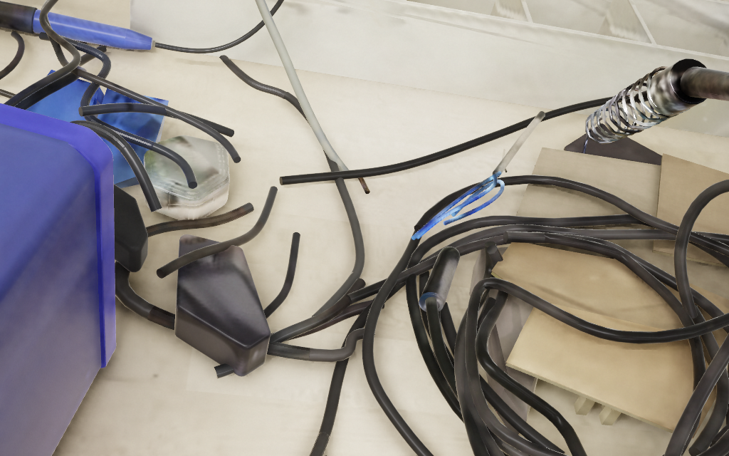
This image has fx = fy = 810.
**Give me the direct distance from the blue tapered cylinder at pixel (58, 25) to the black cable at pixel (371, 376).**
About 354 mm

**Give me the direct distance from the power adapter at pixel (229, 319) to the surface at (47, 386).**
About 101 mm

**Give me the direct distance from the surface at (55, 261) to the soldering iron holder at pixel (613, 144).**
About 462 mm

**Give me the direct distance from the surface at (712, 148) to the surface at (290, 61).**
About 369 mm

**Give me the direct distance from the surface at (1, 333) to the surface at (316, 410).**
About 179 mm

**Out of the soldering iron holder at pixel (613, 144) and the black cable at pixel (371, 376), which one is the farther away?**
The soldering iron holder

**The blue tapered cylinder at pixel (58, 25) and the power adapter at pixel (229, 319): which one is nearer to the camera?**
The power adapter

**closer to camera: the surface at (712, 148) or the surface at (1, 333)?**
The surface at (1, 333)

